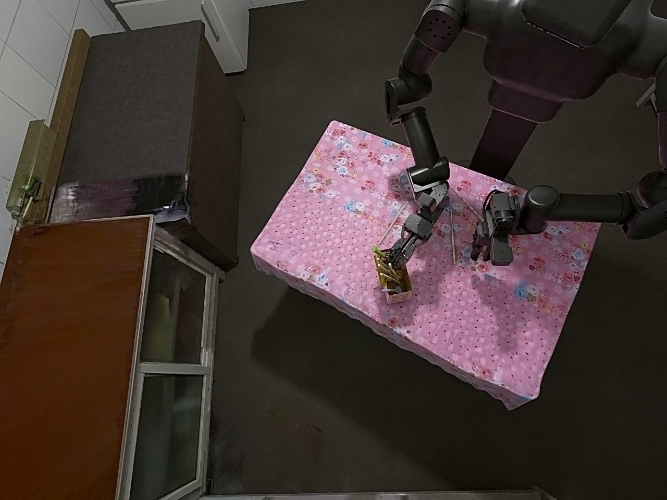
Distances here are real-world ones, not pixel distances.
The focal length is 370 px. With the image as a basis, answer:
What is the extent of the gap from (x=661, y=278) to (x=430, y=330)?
4.904 feet

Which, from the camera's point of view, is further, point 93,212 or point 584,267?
point 93,212

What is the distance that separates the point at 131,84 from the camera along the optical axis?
5.919 feet

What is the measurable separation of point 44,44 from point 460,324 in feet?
7.18

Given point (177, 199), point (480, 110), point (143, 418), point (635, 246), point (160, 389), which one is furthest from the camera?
point (480, 110)

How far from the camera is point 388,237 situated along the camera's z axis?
1332mm

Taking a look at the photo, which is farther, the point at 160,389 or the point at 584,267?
the point at 160,389

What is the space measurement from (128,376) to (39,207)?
872 mm

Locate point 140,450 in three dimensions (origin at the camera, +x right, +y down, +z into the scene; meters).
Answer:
(-0.679, 0.708, 1.297)

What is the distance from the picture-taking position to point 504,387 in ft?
3.68

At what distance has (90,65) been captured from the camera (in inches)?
74.06

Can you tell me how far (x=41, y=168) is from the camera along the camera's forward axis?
61.78 inches

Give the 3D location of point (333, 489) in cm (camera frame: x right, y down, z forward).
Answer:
(-0.1, 112.5, 172.9)

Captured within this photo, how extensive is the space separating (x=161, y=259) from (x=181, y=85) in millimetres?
853

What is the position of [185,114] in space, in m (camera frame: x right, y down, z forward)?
(-0.682, -0.624, 1.698)

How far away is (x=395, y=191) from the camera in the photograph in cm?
138.9

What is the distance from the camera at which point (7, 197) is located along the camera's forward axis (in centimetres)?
148.1

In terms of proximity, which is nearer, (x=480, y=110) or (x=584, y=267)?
(x=584, y=267)

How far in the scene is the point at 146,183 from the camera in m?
1.60

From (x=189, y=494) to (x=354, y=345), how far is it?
98.1cm

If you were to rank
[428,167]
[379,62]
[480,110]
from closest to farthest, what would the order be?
[428,167]
[480,110]
[379,62]

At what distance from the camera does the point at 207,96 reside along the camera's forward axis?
75.19 inches

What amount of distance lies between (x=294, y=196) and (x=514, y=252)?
0.82 meters
